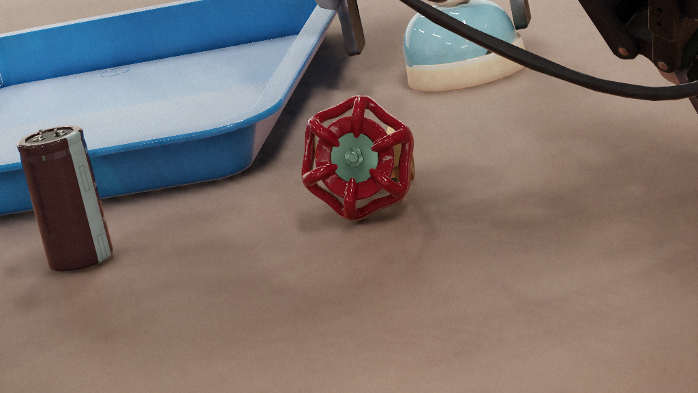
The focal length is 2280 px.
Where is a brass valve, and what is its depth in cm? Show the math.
Position in the image: (364, 153)
Endpoints: (303, 183), (411, 132)
Apparent size = sqrt((411 - 303)^2 + (183 - 132)^2) = 119 px
Actual size: about 5.3 cm
Depth = focal length * actual size / apparent size = 2280 * 5.3 / 119 = 101.5 cm
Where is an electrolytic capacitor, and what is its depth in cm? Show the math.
Position in the image: (48, 181)
Endpoints: (47, 128), (83, 268)
Apparent size = sqrt((83 - 47)^2 + (268 - 128)^2) = 145 px
Actual size: about 6.6 cm
Depth = focal length * actual size / apparent size = 2280 * 6.6 / 145 = 103.8 cm
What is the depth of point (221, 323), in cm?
91.3
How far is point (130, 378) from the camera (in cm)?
87.5
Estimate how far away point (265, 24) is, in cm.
139.2
